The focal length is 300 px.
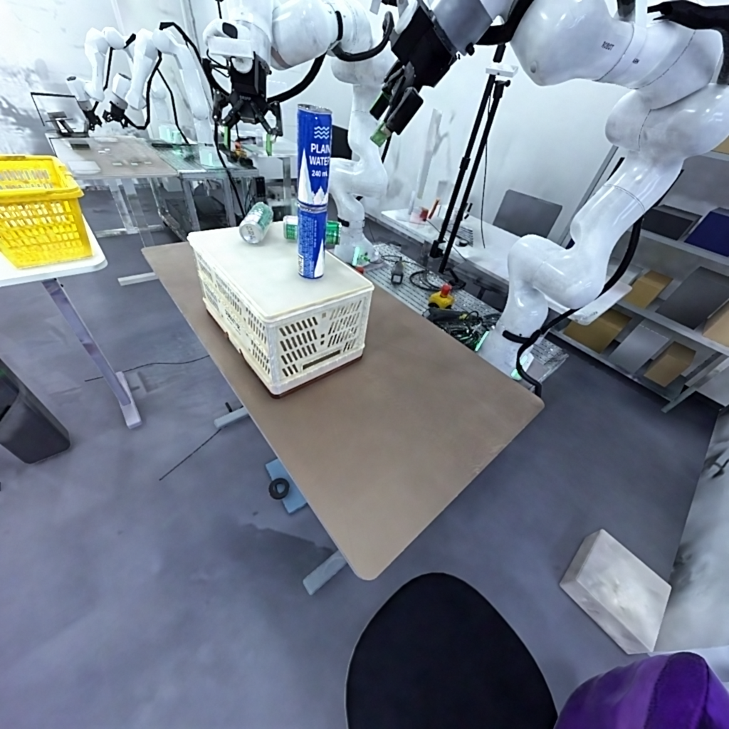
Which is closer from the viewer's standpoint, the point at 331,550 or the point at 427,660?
the point at 427,660

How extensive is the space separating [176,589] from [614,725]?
1.241 meters

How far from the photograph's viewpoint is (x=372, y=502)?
1.687 ft

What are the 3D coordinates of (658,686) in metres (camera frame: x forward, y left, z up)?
(0.486, -0.473, -0.519)

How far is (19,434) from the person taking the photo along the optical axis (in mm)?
1189

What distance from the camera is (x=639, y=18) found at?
1.359 feet

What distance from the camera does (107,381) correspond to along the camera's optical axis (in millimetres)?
1408

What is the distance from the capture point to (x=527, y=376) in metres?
0.938

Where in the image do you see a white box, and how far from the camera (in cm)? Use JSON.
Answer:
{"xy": [616, 603], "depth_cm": 112.2}

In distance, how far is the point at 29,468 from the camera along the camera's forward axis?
4.250ft

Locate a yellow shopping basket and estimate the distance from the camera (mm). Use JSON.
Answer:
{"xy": [63, 240], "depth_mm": 842}

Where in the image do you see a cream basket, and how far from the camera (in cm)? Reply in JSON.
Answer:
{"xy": [279, 285], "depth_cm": 57.8}

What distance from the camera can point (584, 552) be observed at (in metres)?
1.277

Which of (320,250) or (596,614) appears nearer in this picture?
(320,250)

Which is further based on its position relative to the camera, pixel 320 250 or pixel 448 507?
pixel 448 507

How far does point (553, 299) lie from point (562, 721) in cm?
88.5

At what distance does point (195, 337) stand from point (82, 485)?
101.8cm

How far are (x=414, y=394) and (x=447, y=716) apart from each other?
675 mm

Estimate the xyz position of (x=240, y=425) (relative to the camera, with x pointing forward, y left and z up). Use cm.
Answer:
(158.4, 64.8, -32.0)

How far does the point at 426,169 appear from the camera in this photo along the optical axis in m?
1.530

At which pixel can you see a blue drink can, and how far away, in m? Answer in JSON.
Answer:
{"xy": [314, 162], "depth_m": 0.471}
